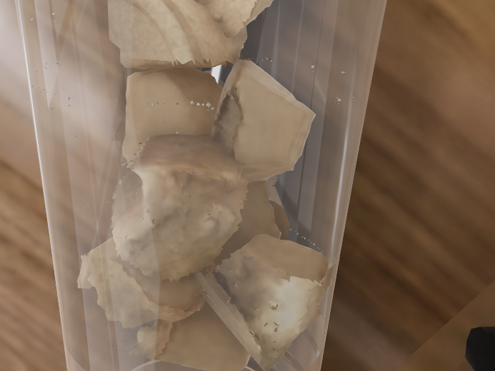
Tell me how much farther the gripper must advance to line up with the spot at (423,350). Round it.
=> 4 inches
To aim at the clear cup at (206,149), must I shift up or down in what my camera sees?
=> Up
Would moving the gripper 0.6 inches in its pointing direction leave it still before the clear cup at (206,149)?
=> Yes
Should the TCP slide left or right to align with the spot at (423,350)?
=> Right
